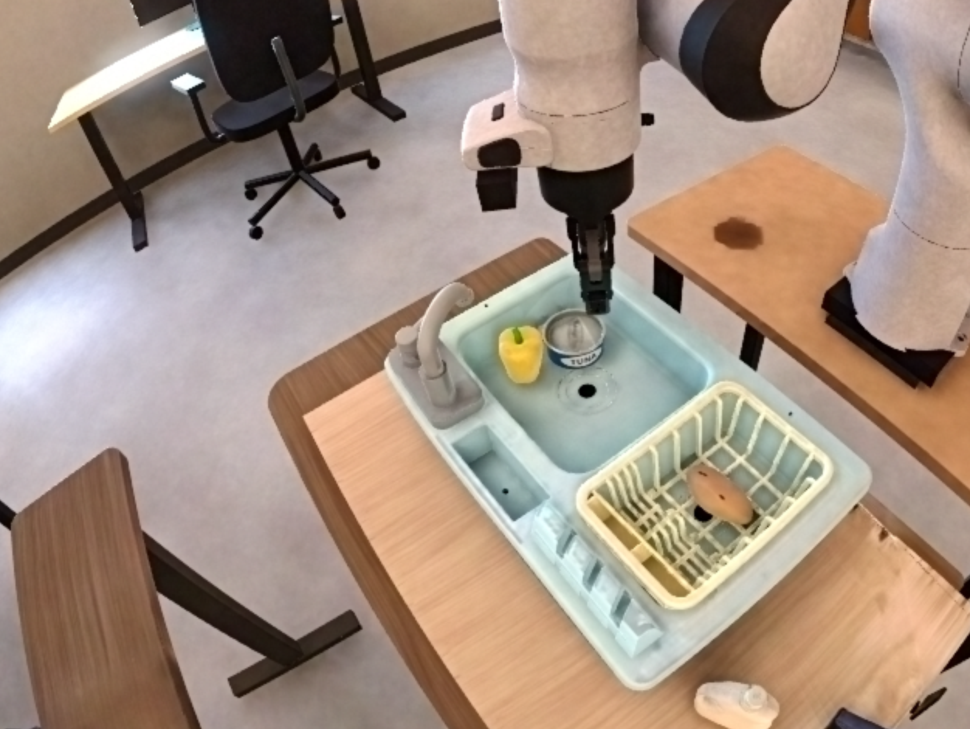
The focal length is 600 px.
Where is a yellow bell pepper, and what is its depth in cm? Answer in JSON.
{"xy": [512, 348], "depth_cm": 57.4}
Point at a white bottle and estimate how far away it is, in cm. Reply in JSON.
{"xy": [727, 697], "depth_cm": 34.2}
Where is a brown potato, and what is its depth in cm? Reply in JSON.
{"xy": [708, 498], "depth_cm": 46.2}
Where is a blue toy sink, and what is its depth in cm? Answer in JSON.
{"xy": [451, 371], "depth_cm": 54.6}
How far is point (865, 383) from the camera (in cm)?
60.6
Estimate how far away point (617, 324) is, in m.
0.642
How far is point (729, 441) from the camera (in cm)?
53.2
